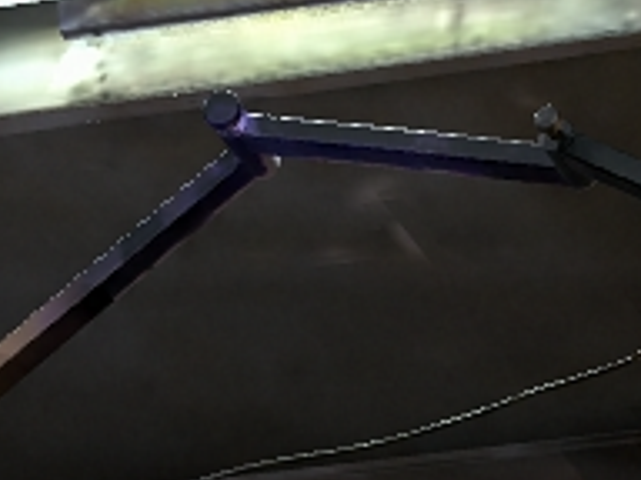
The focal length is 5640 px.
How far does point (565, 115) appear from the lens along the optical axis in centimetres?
433.0

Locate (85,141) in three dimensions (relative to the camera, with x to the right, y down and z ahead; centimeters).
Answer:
(-18.4, -7.7, 441.1)

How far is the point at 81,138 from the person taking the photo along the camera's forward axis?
4406 mm

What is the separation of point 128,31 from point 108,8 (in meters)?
0.023

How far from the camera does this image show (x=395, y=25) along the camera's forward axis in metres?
4.165

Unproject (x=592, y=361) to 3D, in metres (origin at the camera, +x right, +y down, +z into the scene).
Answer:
(0.228, 0.102, 4.718)

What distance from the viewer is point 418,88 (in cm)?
430.4

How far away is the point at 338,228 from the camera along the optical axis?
4.522 meters

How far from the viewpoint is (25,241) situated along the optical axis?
14.999ft

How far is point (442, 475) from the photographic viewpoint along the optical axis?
4.899 m

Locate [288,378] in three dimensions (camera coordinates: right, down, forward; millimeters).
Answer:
(-27, 117, 4777)

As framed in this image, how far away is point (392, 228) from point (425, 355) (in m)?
0.233

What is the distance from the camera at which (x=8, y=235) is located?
14.968 feet

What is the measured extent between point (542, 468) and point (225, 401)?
11.19 inches

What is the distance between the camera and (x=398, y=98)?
432.0 centimetres
